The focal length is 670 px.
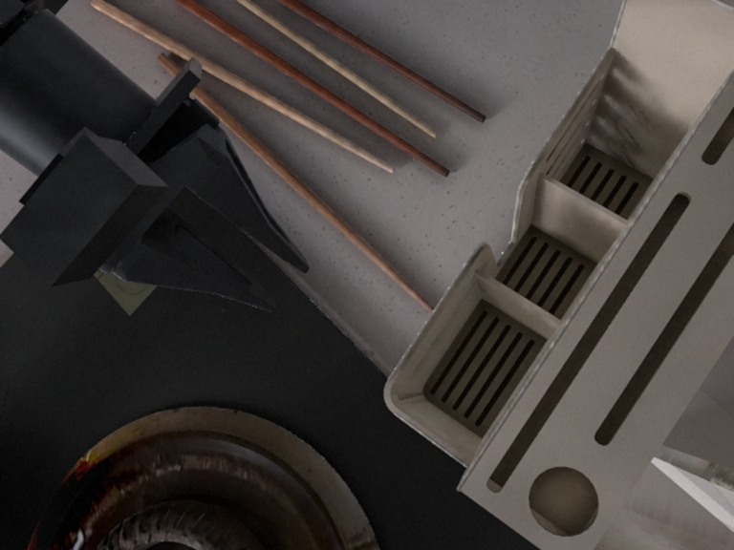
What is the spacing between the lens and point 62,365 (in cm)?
42.1

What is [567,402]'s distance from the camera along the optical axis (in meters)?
0.189

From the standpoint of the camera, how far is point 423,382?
34.2 centimetres

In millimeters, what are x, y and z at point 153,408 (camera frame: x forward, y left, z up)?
(400, 128, -80)

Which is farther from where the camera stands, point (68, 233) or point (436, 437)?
point (436, 437)

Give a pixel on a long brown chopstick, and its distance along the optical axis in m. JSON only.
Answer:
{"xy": [301, 188], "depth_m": 0.405}

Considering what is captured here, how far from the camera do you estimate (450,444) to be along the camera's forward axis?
0.248 m

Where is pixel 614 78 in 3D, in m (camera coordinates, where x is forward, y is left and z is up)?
(0.276, -0.102, 0.081)

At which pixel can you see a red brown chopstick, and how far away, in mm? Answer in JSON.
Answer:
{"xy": [392, 63], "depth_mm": 405}

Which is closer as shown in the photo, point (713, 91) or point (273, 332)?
point (713, 91)

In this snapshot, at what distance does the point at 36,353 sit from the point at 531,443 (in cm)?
35.0

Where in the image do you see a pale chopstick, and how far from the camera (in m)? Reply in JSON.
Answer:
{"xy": [272, 19], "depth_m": 0.431}

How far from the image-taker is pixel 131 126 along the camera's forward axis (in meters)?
0.268

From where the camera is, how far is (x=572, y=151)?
0.325 meters

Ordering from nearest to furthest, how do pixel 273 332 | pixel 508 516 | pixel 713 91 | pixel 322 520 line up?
pixel 508 516 → pixel 713 91 → pixel 322 520 → pixel 273 332

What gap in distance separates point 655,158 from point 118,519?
35.2 centimetres

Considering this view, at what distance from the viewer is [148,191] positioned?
0.208 meters

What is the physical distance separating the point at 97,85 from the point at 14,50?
0.098 feet

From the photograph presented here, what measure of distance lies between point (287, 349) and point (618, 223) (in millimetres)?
200

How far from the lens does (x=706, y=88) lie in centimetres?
24.2
